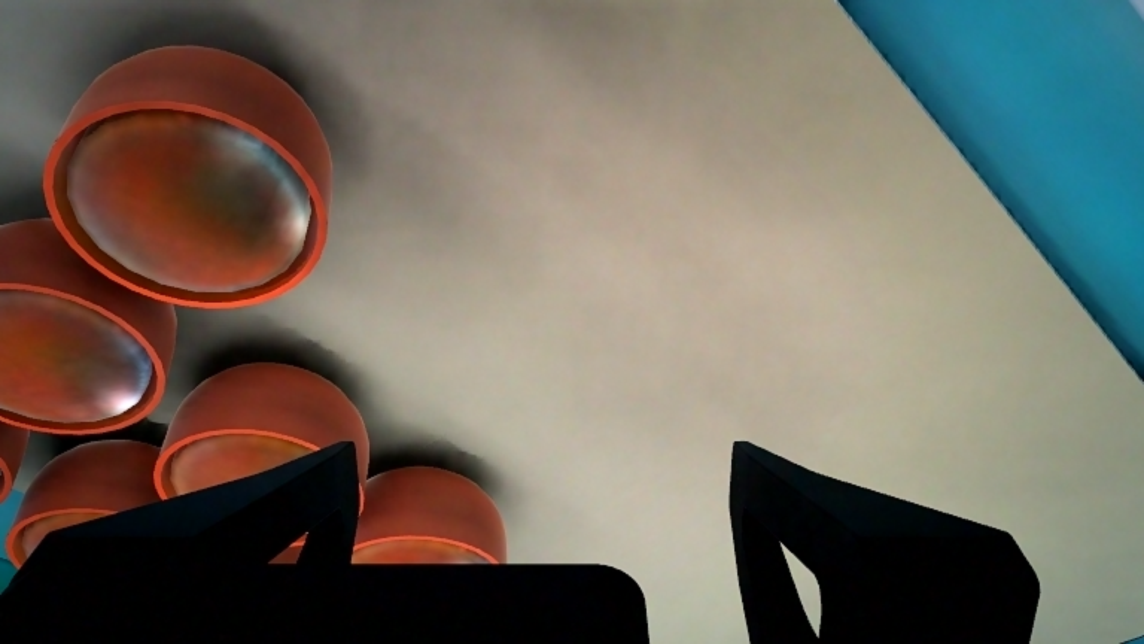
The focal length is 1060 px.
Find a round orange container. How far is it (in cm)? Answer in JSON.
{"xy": [225, 230], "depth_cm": 22.2}
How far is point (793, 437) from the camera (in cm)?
32.6
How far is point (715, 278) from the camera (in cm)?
27.9
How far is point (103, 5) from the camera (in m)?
0.22
